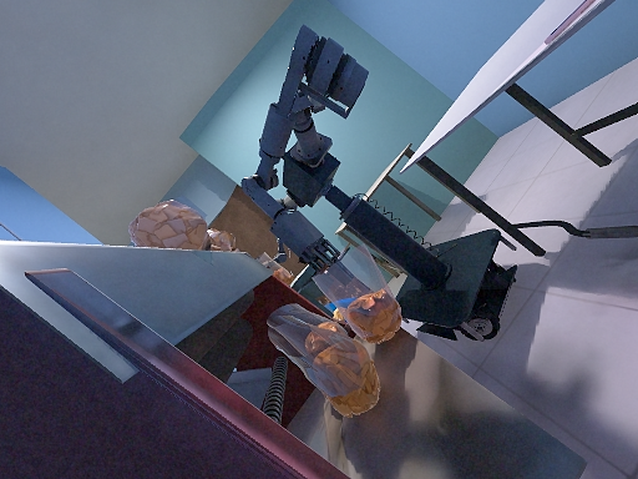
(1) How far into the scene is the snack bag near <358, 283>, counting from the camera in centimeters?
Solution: It's 41.9 cm away.
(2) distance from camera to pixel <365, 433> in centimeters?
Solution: About 34.5 cm.
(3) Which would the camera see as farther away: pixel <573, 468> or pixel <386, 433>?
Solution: That would be pixel <386, 433>.
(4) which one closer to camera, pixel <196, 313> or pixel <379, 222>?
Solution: Looks like pixel <196, 313>.
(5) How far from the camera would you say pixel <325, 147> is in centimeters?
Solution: I'd say 83.7 cm.
